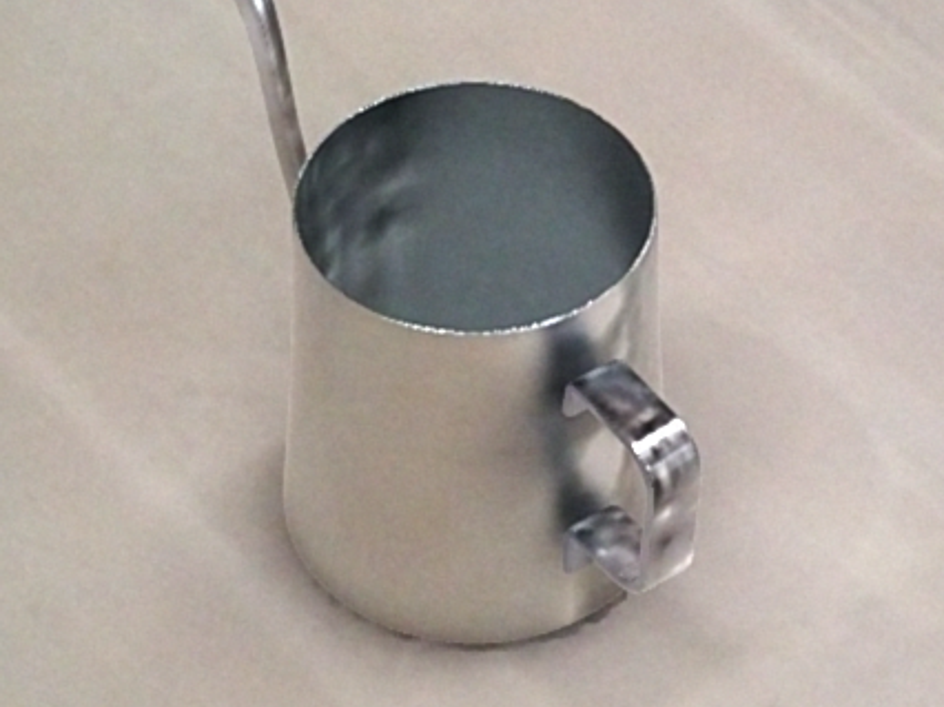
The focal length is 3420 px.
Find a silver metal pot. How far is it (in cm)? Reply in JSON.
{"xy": [510, 315], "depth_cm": 66.4}
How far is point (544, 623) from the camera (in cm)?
62.4
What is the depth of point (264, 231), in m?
0.698
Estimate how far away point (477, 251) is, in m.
0.650
